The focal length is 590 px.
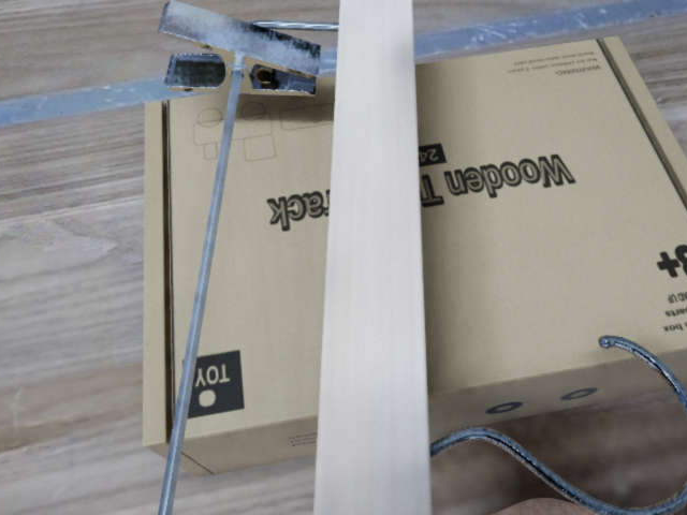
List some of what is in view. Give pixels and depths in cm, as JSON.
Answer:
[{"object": "long wooden beam", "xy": [361, 318], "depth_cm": 15.8}]

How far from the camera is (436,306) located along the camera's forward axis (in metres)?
0.201

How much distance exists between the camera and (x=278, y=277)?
0.689 feet

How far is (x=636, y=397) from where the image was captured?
0.244m

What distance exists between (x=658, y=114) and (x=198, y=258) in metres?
0.192

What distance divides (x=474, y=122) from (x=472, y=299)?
0.263ft

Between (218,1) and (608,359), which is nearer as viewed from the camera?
(608,359)

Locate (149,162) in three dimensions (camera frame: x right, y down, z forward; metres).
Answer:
(-0.077, -0.038, 0.238)

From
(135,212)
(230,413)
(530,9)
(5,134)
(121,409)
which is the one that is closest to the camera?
(230,413)

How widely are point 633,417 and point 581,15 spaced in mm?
248

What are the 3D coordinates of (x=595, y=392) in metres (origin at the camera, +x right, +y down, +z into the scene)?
(0.097, 0.052, 0.224)

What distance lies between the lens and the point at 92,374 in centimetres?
26.2

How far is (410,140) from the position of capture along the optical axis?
0.616 feet

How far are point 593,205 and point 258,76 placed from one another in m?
0.133

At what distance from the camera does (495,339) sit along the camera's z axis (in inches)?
7.65

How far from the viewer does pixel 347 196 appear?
17.7 cm

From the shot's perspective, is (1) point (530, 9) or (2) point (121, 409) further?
(1) point (530, 9)

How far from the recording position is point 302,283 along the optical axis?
0.208 m
